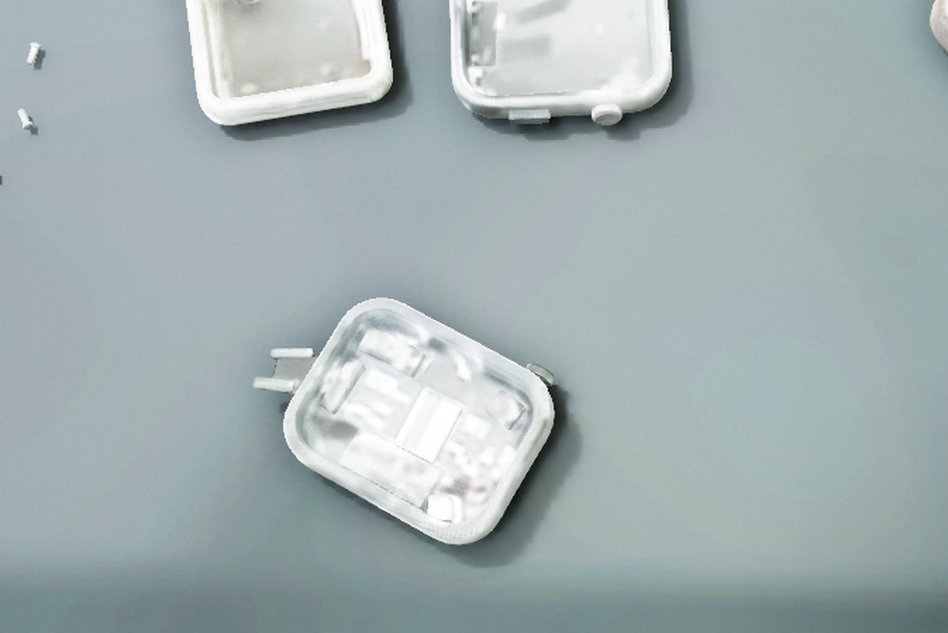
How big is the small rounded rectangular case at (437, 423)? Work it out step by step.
Physical size ≈ 4.9 cm
Endpoints: (303, 348), (526, 473)
Size in pixels = √((526 - 303)² + (473 - 348)²) = 256 px
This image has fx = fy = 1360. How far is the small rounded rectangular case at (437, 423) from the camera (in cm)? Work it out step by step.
Depth = focal length · physical size / size in pixels = 1360 · 4.9 / 256 = 26.0 cm
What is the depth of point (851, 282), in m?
0.268
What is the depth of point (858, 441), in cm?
26.1
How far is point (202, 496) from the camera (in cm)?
25.9
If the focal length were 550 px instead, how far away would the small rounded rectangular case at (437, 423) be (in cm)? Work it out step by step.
Depth = focal length · physical size / size in pixels = 550 · 4.9 / 256 = 10.5 cm
